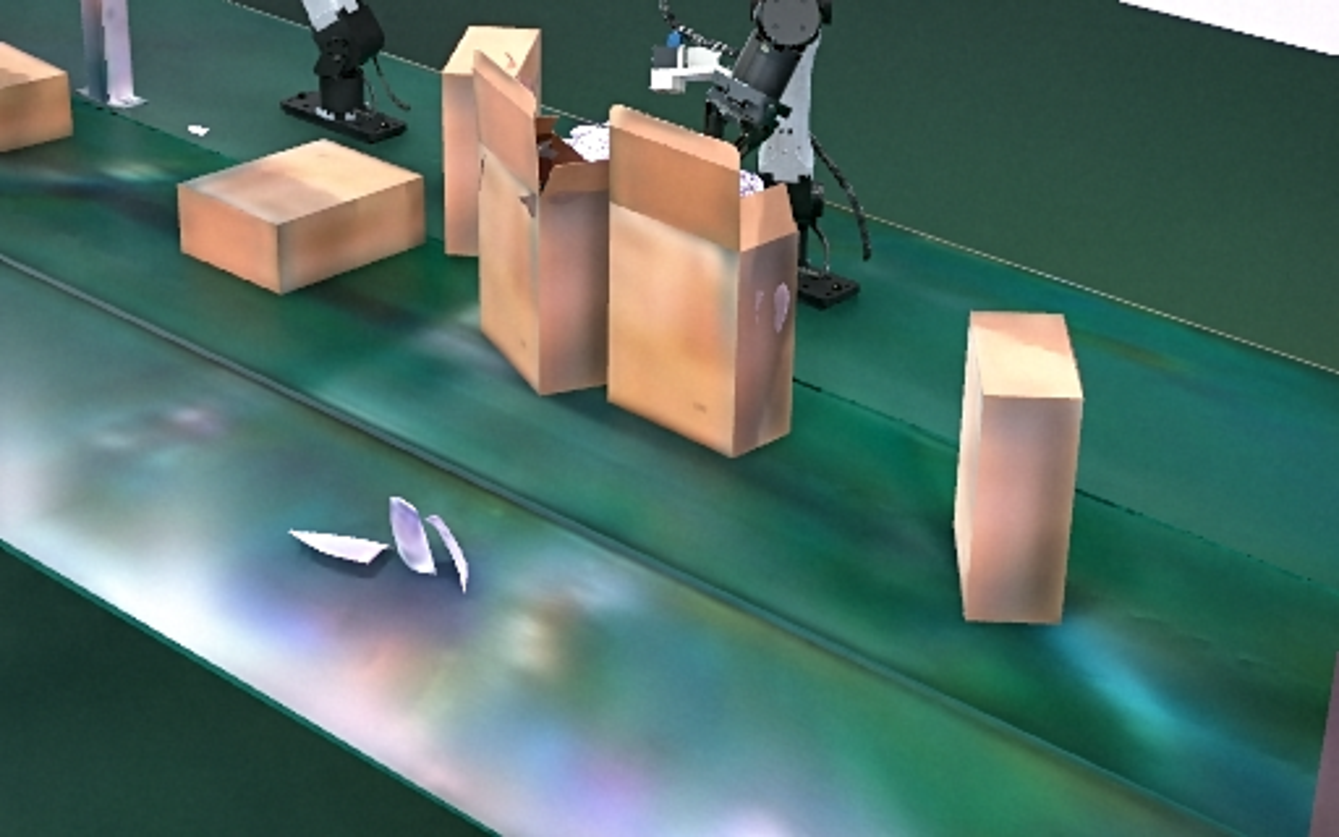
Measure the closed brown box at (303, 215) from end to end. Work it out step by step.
Actual size ≈ 30.7 cm
Edges: (183, 253), (423, 179)
Apparent size = √((423 − 183)² + (253 − 179)²) = 251 px
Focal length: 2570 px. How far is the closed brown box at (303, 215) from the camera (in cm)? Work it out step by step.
Distance = focal length × actual size / apparent size = 2570 × 30.7 / 251 = 314.3 cm
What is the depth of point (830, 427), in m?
2.755
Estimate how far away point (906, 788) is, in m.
2.132
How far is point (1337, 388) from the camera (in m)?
2.859
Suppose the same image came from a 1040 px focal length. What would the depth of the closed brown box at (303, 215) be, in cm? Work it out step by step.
Distance = focal length × actual size / apparent size = 1040 × 30.7 / 251 = 127.2 cm
